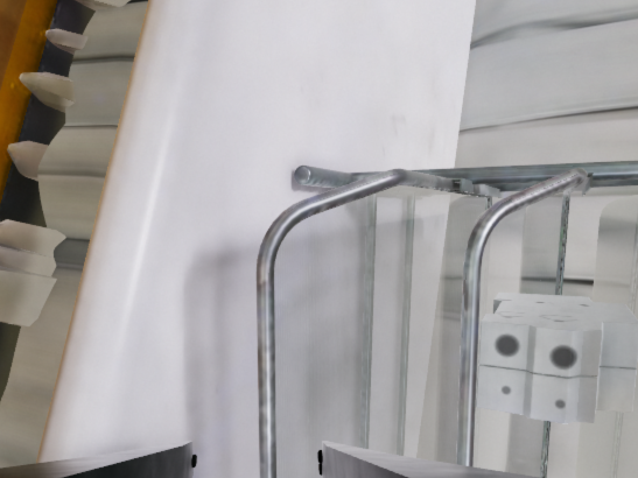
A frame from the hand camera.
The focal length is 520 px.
Can you measure the white circuit breaker near <575, 378> to point <74, 74>?
Approx. 0.856 metres.
Let me check the distance from point <371, 72> to point <231, 189>.
Approx. 0.177 metres.
Compared with point <231, 189>, is point <168, 182> closer to the camera?
Yes.
What's the depth to the white circuit breaker near <575, 378>?
Approx. 0.181 metres.
Pick the farther one: point <497, 54> or point <432, 62>.
Point <497, 54>.
How far back is point <74, 74> relative to point <371, 72>, as seen by the camera?
Approx. 0.476 metres.
What is the depth value of point <256, 349>?
Approx. 0.226 metres.
